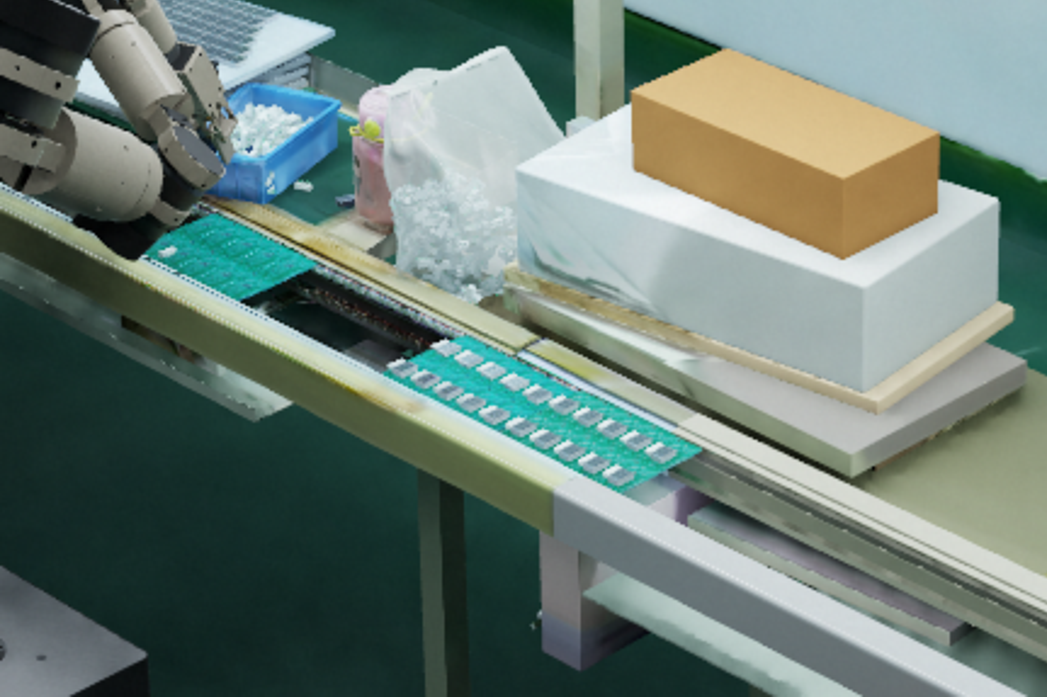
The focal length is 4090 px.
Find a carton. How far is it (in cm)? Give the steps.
Position in the image: (732, 156)
Opposite edges: (632, 92), (934, 213)
Apparent span = sqrt((934 - 632)^2 + (213 - 92)^2) = 325 px
Actual span ≈ 36.3 cm
Depth = focal length * actual span / apparent span = 4090 * 36.3 / 325 = 456.8 cm
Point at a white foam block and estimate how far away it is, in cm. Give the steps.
Position in the image: (749, 297)
Opposite edges: (515, 193), (991, 308)
Apparent span = sqrt((991 - 515)^2 + (308 - 193)^2) = 490 px
Actual span ≈ 54.6 cm
Depth = focal length * actual span / apparent span = 4090 * 54.6 / 490 = 455.7 cm
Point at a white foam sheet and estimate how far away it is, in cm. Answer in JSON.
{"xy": [292, 42], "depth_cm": 504.6}
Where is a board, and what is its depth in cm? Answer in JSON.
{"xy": [924, 409], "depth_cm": 437.2}
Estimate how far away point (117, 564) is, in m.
5.472
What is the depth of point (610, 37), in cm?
483.5
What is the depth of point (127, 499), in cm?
562.7
